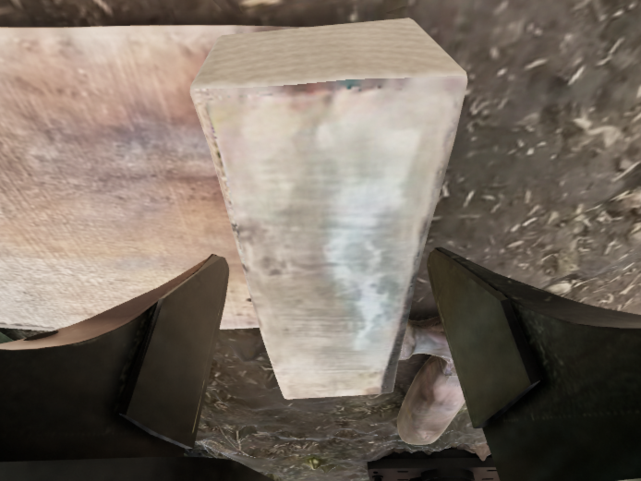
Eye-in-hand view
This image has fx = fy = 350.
Q1. Is point (19, 35) located on the left relative to the gripper in this image?
A1. yes

Q2. Is point (64, 285) located on the left relative to the gripper in this image?
A2. yes

Q3. With 2.8 inches more along my pointing direction, would I still be short of point (19, 35)?
A3. no

Q4. Give the along-axis distance from the fingertip plane to point (64, 285).
A4. 0.6 inches

